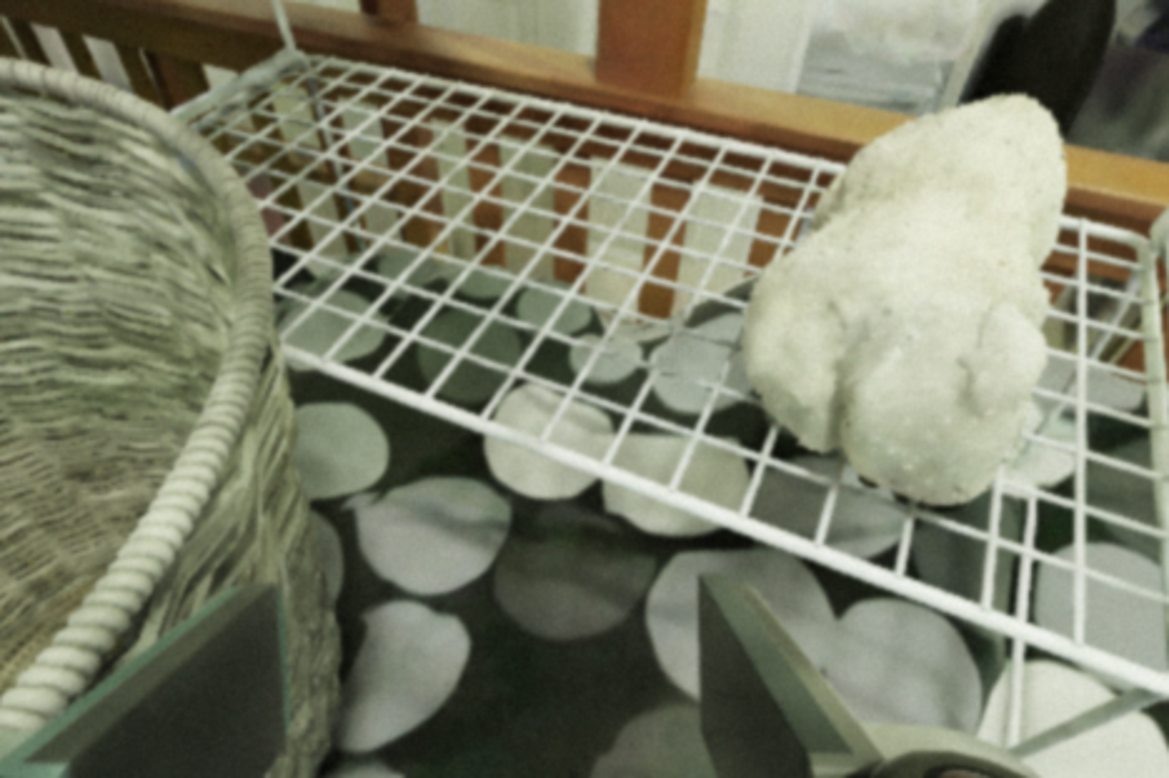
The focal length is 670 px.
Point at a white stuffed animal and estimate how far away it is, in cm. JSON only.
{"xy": [914, 213], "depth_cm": 22.3}
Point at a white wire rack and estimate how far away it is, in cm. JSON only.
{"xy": [1165, 481], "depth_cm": 24.6}
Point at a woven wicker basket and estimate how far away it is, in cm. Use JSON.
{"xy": [163, 378], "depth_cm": 28.5}
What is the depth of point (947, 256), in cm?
21.1
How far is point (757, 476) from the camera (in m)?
0.248
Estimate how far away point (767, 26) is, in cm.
117.7
